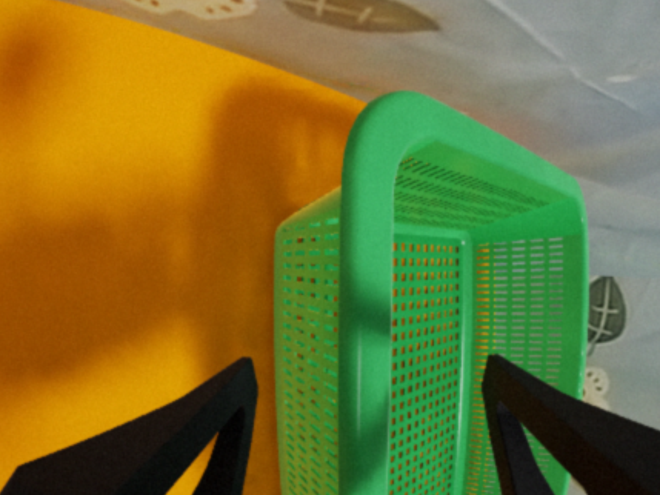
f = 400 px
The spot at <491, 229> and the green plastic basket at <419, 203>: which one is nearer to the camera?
That would be the green plastic basket at <419, 203>.

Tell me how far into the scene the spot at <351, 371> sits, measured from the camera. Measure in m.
I'd estimate 0.109 m.

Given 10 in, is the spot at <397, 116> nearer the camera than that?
yes

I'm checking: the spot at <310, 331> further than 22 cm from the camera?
no

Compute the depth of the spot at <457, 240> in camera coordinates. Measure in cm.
Its depth is about 32.2 cm.

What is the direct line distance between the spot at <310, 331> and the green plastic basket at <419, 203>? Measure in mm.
Just about 100 mm.

